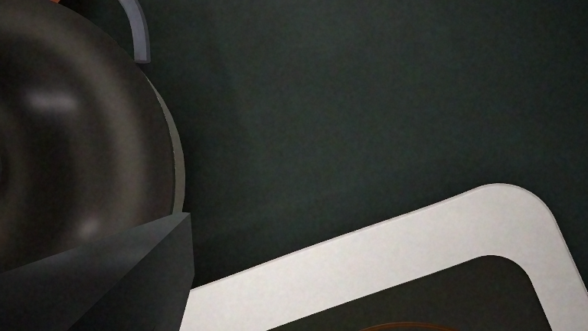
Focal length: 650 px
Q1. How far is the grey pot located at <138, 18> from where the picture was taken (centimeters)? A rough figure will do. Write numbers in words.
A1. twenty-one centimetres

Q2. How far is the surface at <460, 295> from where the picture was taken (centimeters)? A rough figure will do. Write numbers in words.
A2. twenty-one centimetres

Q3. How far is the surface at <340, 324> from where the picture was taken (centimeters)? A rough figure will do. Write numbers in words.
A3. twenty-two centimetres

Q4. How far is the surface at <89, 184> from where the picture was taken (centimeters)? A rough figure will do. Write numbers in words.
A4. nineteen centimetres

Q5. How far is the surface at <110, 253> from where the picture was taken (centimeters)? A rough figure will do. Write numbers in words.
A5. seven centimetres

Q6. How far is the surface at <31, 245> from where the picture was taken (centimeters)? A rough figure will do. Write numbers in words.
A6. nineteen centimetres

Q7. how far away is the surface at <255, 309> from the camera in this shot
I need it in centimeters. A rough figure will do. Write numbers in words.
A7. twenty-two centimetres

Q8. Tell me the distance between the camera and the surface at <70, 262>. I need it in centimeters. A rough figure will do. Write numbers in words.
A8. six centimetres

